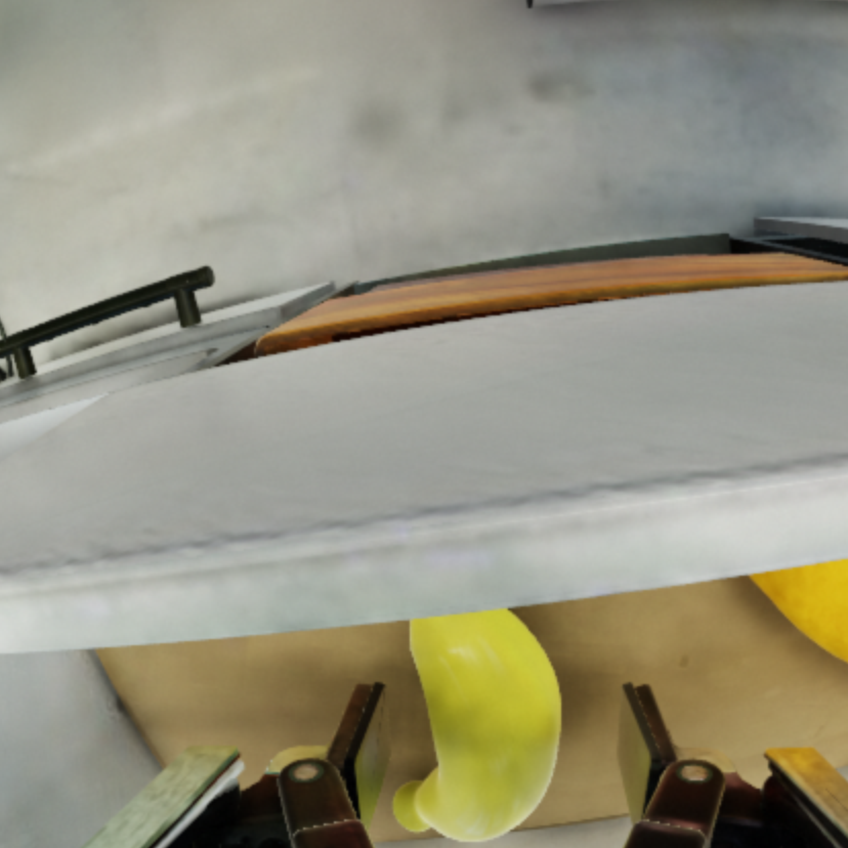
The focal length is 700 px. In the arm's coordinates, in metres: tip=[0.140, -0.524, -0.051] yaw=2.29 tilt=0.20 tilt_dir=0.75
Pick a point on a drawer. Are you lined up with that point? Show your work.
Drawer: pixel (54, 373)
Where the gripper would land: (504, 683)
Offset right in the picture ≈ -0.328 m
Offset up in the picture ≈ 0.026 m
Picture right, in the arm's axes = (cos(yaw), sin(yaw)) = (cos(2.29), sin(2.29)) = (-0.659, 0.752)
Picture up, in the arm's axes = (-sin(yaw), cos(yaw)) = (-0.752, -0.659)
Move = offset right · picture right + offset up · picture up = -0.328 · (-0.659, 0.752) + 0.026 · (-0.752, -0.659) = (0.197, -0.264) m
New position = tip + move = (0.140, -0.524) + (0.197, -0.264) = (0.337, -0.788) m
Distance to move = √(0.197² + (-0.264)²) = 0.329 m
Lined up (within 0.02 m)? 0.329 ≥ 0.02, so no
